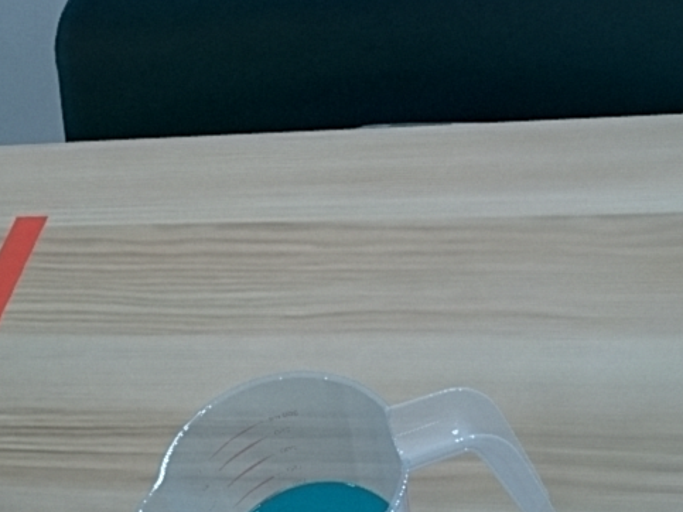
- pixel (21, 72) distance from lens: 147.0cm
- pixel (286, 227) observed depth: 75.0cm
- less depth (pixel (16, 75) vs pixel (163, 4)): pixel (163, 4)
